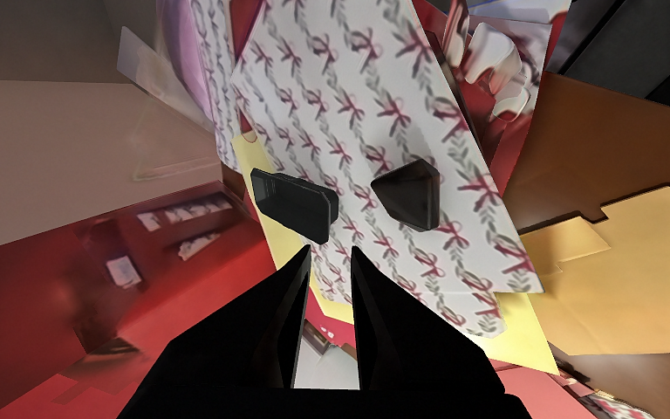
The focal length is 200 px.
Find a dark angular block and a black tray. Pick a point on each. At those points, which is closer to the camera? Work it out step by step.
Dark angular block: at (411, 182), depth ≈ 12.1 cm
Black tray: at (274, 192), depth ≈ 23.5 cm
Comparison: 12.1 < 23.5
Closer: dark angular block
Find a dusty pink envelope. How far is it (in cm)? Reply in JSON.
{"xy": [578, 387], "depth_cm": 19.3}
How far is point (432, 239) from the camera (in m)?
0.14
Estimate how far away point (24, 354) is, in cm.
20.2
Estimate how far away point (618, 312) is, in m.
0.16
